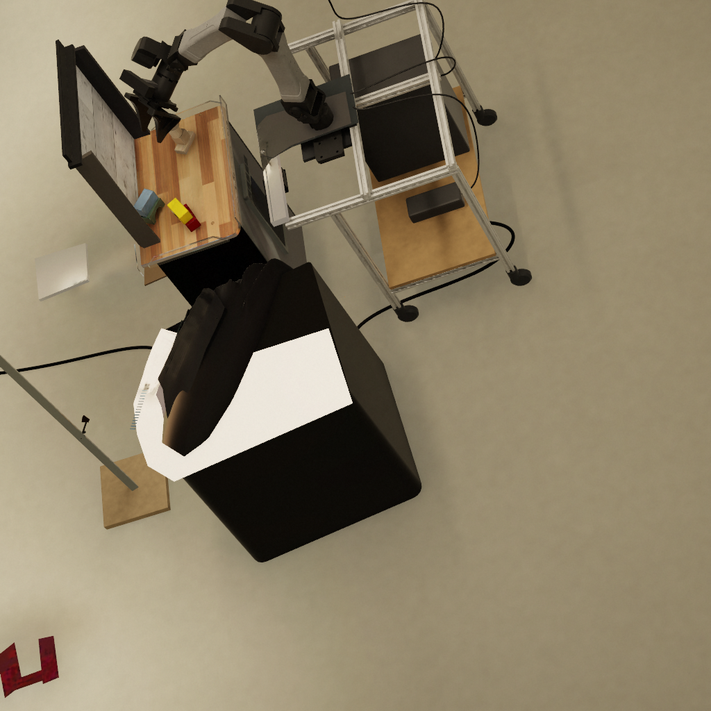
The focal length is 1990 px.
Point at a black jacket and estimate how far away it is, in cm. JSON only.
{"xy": [194, 407], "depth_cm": 448.3}
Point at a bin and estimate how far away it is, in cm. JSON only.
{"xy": [284, 487], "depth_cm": 459.0}
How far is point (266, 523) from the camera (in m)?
4.696
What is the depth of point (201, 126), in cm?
486.6
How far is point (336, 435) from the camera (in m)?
4.473
